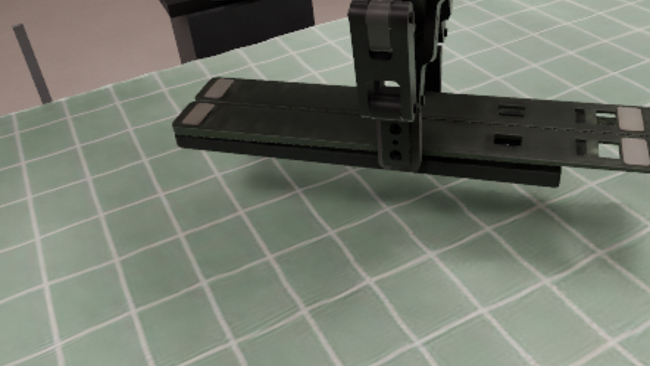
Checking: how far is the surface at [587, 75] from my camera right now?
50.4 cm.
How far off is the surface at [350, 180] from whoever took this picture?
42.6 cm.
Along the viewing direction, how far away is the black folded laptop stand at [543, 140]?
33.5 cm.
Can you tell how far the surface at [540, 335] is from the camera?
31.2 cm.
